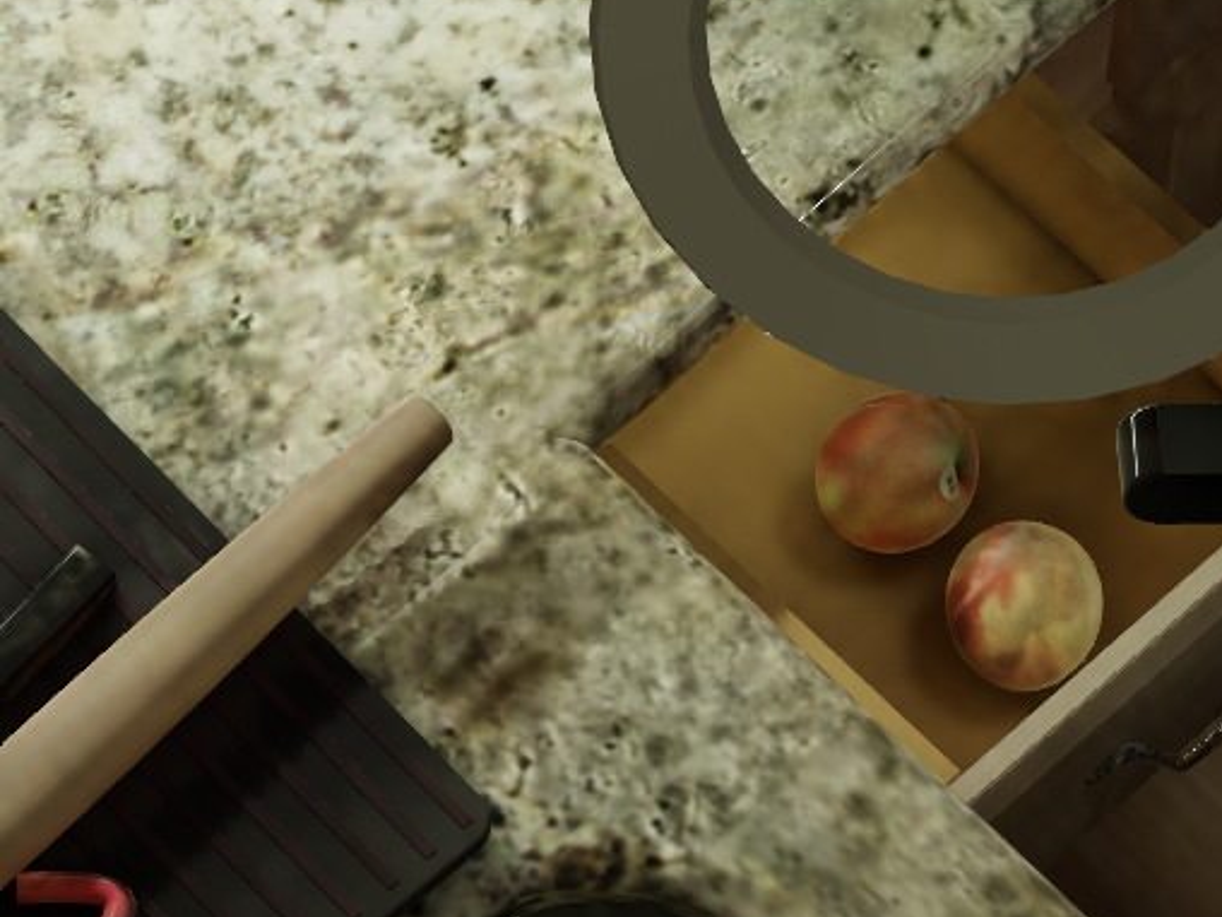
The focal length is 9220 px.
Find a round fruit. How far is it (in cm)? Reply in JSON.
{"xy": [896, 504], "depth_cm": 379.5}
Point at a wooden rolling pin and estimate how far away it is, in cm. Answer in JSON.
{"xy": [333, 504], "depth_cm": 359.8}
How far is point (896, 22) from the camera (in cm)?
377.3
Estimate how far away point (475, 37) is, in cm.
375.6
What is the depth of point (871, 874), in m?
3.594
